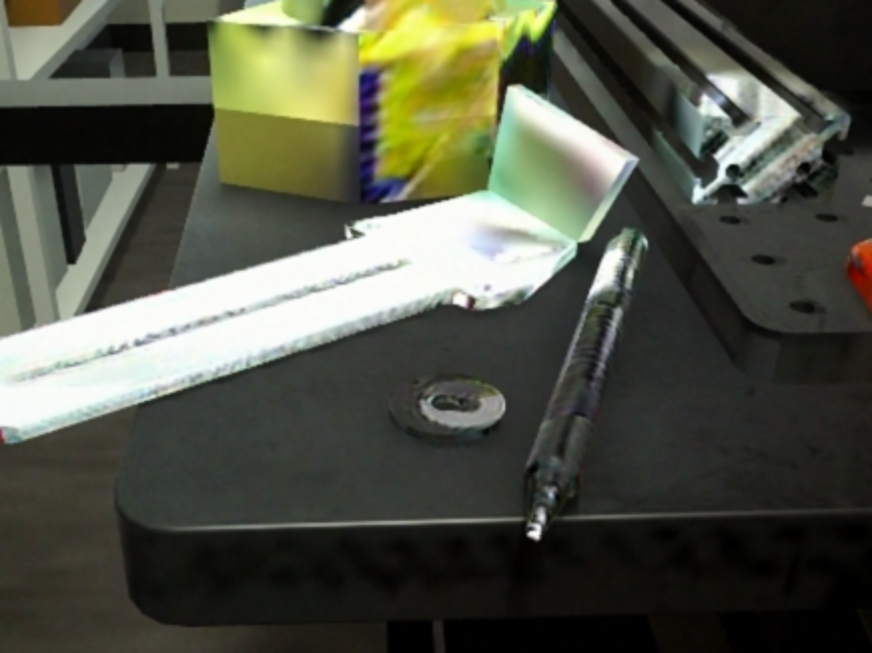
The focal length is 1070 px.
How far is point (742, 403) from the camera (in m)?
0.23
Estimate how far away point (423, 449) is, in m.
0.22
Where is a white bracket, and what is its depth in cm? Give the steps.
Position in the image: (245, 321)
Opposite edges: (0, 439), (617, 145)
Size in the image = sqrt((617 - 0)**2 + (439 - 145)**2) = 683 px
Actual size ~ 16.8 cm
Distance from the camera = focal length * actual size / size in the image = 1070 * 16.8 / 683 = 26.3 cm
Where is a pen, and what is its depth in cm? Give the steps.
Position in the image: (568, 457)
Opposite edges: (559, 376), (607, 393)
Size in the image = sqrt((607 - 559)**2 + (393 - 376)**2) = 51 px
Actual size ~ 1.0 cm
Distance from the camera = focal length * actual size / size in the image = 1070 * 1.0 / 51 = 21.0 cm
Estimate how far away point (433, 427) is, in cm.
22.0
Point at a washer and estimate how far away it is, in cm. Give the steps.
Position in the image: (415, 403)
Opposite edges: (388, 407), (504, 407)
Size in the image = 504 - 388 = 116 px
Actual size ~ 2.5 cm
Distance from the camera = focal length * actual size / size in the image = 1070 * 2.5 / 116 = 23.1 cm
